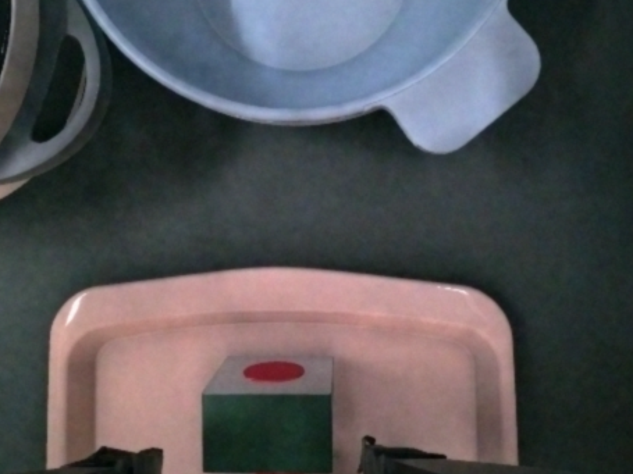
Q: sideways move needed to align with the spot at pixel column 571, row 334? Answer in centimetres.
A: 9.9cm right
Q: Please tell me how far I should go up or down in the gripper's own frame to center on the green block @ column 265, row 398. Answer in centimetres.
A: 1.2cm up
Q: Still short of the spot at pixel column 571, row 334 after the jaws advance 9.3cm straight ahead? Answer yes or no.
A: no
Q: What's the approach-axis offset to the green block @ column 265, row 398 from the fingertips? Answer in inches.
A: 0.3in
